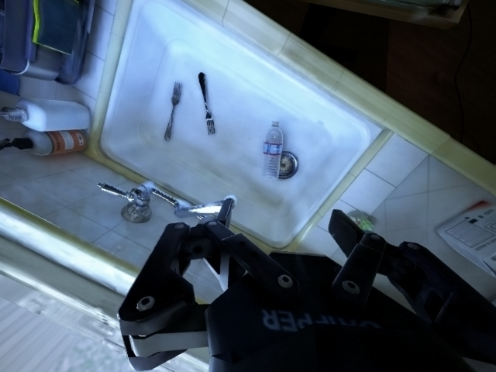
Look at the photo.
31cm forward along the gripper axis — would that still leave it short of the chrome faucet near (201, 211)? no
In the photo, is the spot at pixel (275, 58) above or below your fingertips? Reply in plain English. The spot at pixel (275, 58) appears above the fingertips in the photo.
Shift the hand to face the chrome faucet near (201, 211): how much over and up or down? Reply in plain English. Move the gripper 13.5cm to the left and 10.5cm down.
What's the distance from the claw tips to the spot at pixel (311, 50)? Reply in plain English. About 43.3cm from the spot at pixel (311, 50).
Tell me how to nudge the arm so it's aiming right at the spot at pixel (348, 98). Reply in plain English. 21.0cm to the right and 13.3cm up to line up with the spot at pixel (348, 98).
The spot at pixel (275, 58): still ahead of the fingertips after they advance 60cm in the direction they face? no
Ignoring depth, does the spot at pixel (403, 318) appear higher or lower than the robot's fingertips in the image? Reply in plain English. The spot at pixel (403, 318) is lower in the image.
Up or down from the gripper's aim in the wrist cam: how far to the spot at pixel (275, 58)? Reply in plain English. Approximately 22.5cm up.
